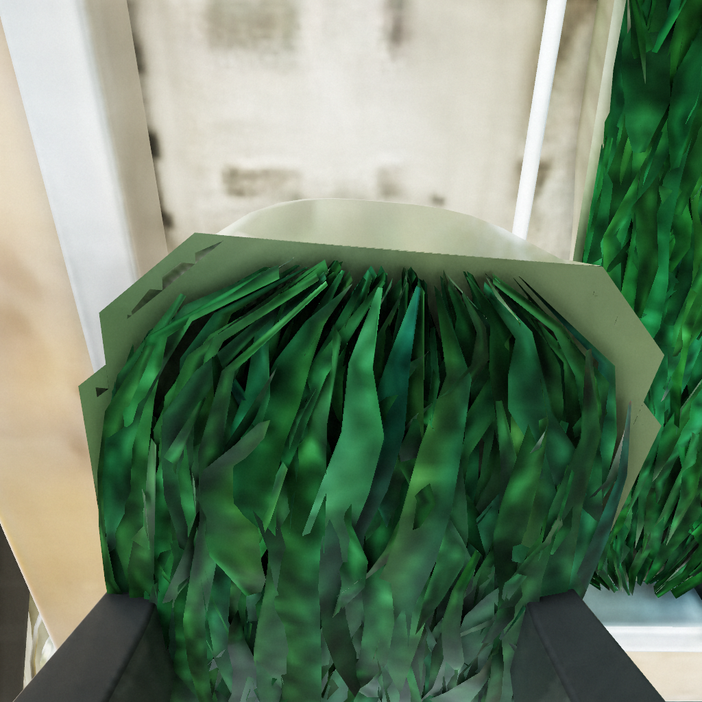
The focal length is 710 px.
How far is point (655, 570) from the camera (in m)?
0.160
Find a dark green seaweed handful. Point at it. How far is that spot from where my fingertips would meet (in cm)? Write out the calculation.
Where the fingertips would meet: pixel (335, 568), depth ≈ 10.1 cm
Dark green seaweed handful: pixel (270, 369), depth ≈ 6.6 cm
Forward = object depth - fingertip depth = 6.6 - 10.1 = -3.5 cm
Right of the fingertips ≈ -0.5 cm
Down from the fingertips ≈ -2.9 cm
Straight-line distance = sqrt(forward^2 + right^2 + down^2) = sqrt((-3.5)^2 + (-0.5)^2 + (-2.9)^2) = 4.6 cm
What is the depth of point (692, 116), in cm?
9.8
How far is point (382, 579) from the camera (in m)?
0.083
